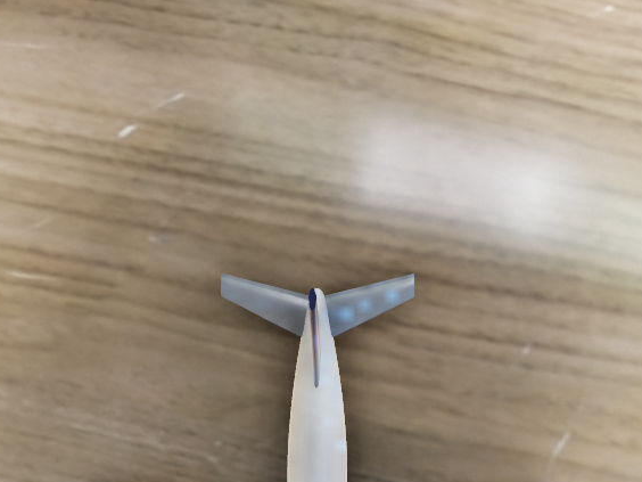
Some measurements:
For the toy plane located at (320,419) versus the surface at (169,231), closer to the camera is the toy plane located at (320,419).
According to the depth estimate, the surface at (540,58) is 0.179 metres from the camera.
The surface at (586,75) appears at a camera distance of 0.178 metres.
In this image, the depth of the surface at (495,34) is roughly 0.179 metres.
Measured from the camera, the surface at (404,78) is 0.180 metres away.
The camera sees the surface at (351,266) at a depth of 0.178 metres.
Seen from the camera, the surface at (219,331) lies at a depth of 0.178 metres.
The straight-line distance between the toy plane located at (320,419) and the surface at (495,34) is 0.121 metres.
